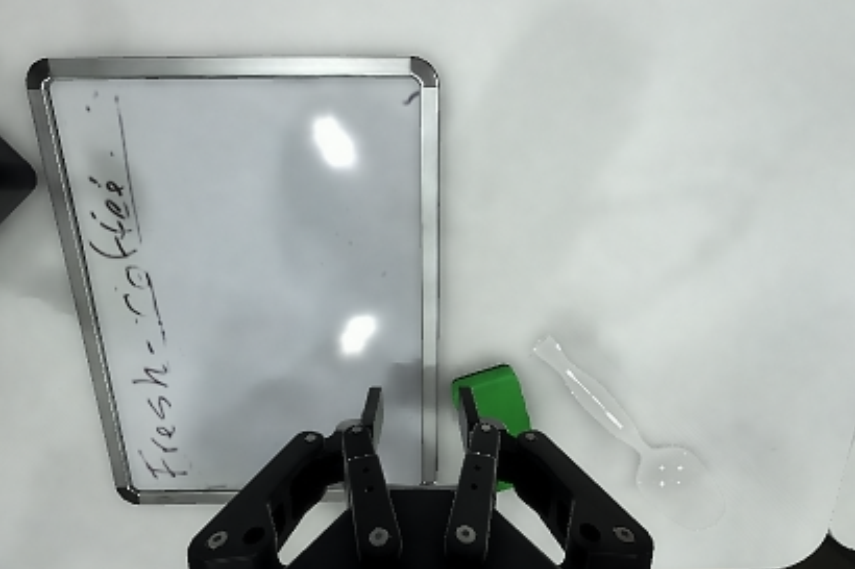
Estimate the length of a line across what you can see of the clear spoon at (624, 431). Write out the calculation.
Actual size ≈ 21.7 cm
Edge pixels: (536, 343), (717, 523)
Size in pixels = √((717 − 536)² + (523 − 343)²) = 255 px
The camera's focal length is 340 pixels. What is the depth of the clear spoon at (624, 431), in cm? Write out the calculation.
Distance = focal length × actual size ÷ size in pixels = 340 × 21.7 ÷ 255 = 28.9 cm
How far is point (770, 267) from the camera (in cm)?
28.0
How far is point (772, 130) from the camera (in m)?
0.259
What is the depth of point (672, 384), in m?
0.301
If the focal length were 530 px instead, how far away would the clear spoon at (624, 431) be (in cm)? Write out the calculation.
Distance = focal length × actual size ÷ size in pixels = 530 × 21.7 ÷ 255 = 45.1 cm
